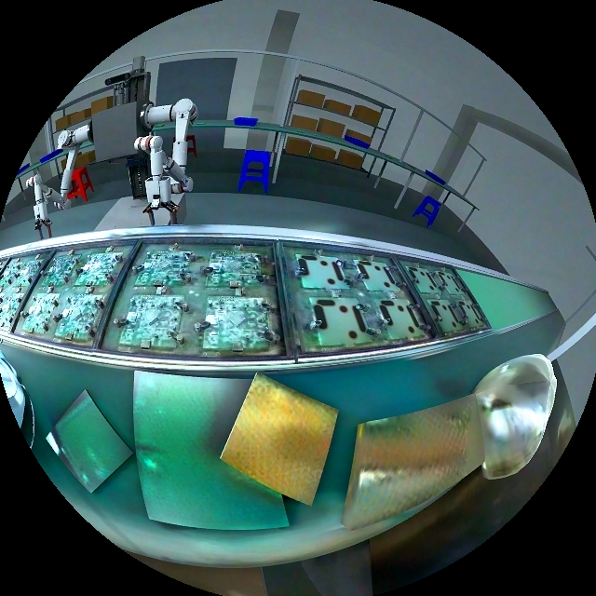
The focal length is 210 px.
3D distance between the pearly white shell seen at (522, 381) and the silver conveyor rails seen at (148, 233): 86cm
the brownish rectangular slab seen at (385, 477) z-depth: 18cm
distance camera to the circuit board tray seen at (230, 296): 34cm
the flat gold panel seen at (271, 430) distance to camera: 20cm
